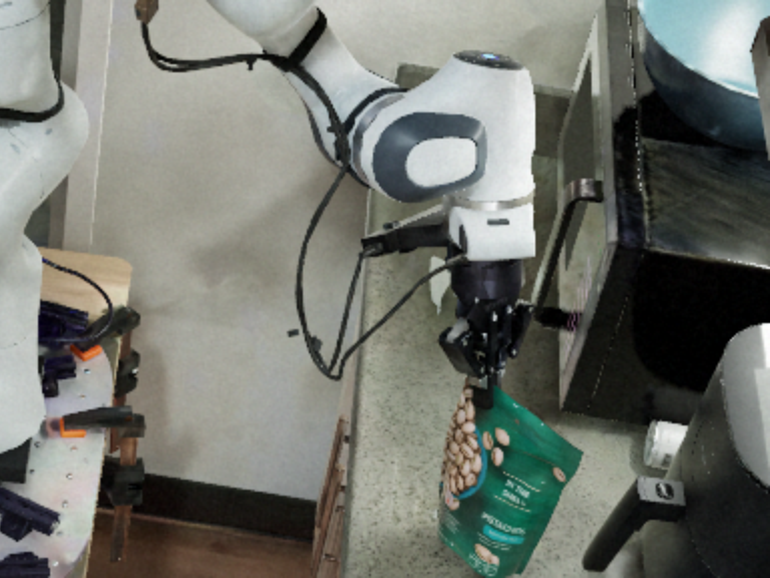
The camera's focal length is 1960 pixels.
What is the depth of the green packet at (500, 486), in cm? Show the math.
Actual size ≈ 13.0 cm
Edges: (443, 456), (551, 513)
Size in pixels = √((551 - 443)² + (513 - 456)²) = 122 px
Depth = focal length · actual size / size in pixels = 1960 · 13.0 / 122 = 208.9 cm
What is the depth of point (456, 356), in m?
1.901
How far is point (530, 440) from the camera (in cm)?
193.7
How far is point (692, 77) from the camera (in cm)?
207.2
